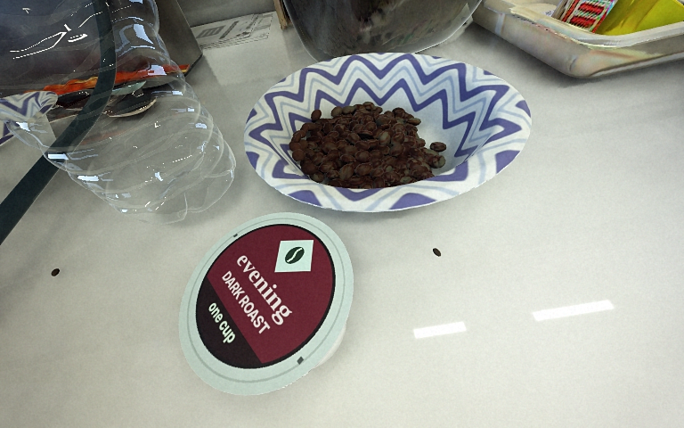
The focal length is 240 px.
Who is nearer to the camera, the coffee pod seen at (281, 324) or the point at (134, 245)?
The coffee pod seen at (281, 324).

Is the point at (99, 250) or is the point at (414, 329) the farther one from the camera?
The point at (99, 250).

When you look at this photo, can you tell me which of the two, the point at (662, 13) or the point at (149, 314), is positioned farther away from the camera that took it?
The point at (662, 13).

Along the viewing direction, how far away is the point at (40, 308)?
Approx. 12.1 cm.

